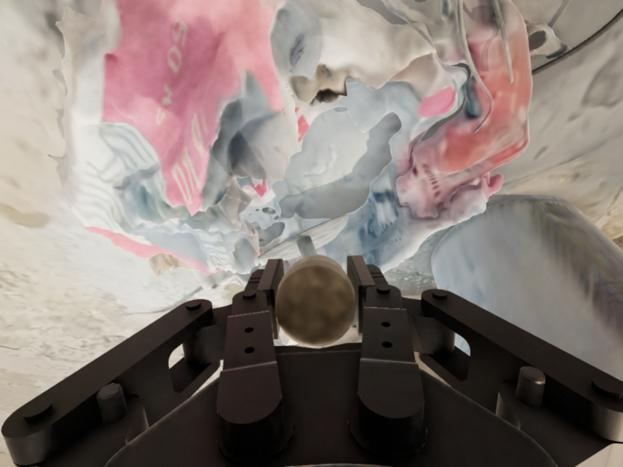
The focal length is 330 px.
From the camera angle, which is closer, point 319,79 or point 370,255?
point 319,79

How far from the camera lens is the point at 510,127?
35.9cm

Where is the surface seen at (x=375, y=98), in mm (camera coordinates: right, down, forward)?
(71, -149, 357)

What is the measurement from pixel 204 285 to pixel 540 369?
586 mm

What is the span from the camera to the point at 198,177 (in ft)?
0.892

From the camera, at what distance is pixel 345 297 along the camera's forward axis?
0.357ft

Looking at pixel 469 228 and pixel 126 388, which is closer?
pixel 126 388

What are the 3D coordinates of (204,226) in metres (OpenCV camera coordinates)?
(-0.107, -0.007, 0.327)

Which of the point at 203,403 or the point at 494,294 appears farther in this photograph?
the point at 494,294

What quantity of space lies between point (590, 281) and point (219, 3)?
50.8 centimetres

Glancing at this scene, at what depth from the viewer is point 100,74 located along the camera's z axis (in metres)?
0.257

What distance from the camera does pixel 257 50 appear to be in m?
0.256

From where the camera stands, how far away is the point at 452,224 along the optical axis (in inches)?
15.66

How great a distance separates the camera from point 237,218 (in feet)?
1.048

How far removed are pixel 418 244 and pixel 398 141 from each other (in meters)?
0.131

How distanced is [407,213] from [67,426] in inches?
15.75

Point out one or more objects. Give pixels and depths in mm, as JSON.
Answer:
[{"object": "trowel", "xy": [314, 303], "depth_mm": 105}, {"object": "dark cord", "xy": [599, 31], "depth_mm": 322}]

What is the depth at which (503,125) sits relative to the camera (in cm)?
36.0
